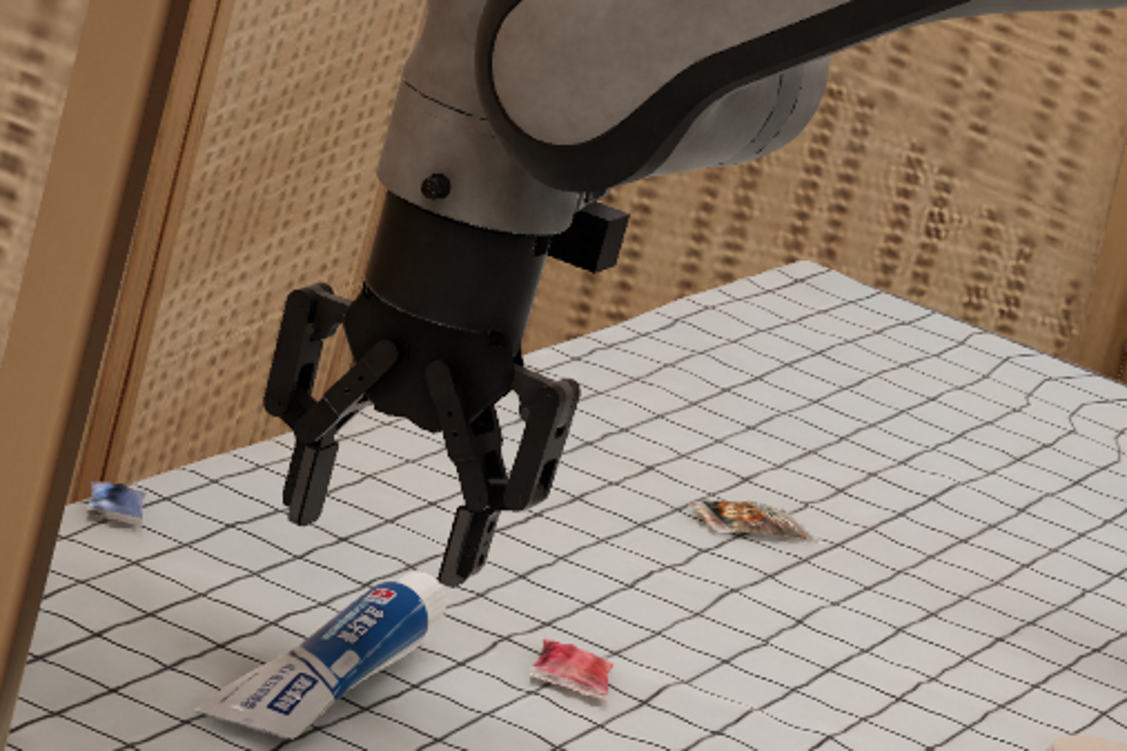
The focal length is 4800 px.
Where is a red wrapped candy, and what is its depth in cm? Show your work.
Location: (589, 671)
Edges: (539, 656), (607, 678)
Apparent size = sqrt((607 - 539)^2 + (678 - 656)^2) = 71 px
Actual size ≈ 3.4 cm
Depth = focal length * actual size / apparent size = 4800 * 3.4 / 71 = 229.9 cm
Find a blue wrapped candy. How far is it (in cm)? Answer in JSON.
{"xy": [116, 498], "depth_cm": 227.6}
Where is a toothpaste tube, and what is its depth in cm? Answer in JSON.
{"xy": [357, 638], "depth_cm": 213.9}
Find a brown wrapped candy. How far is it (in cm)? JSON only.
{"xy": [727, 518], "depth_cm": 251.7}
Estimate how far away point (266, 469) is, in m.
2.405
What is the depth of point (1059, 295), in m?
3.149
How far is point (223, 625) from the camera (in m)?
2.181
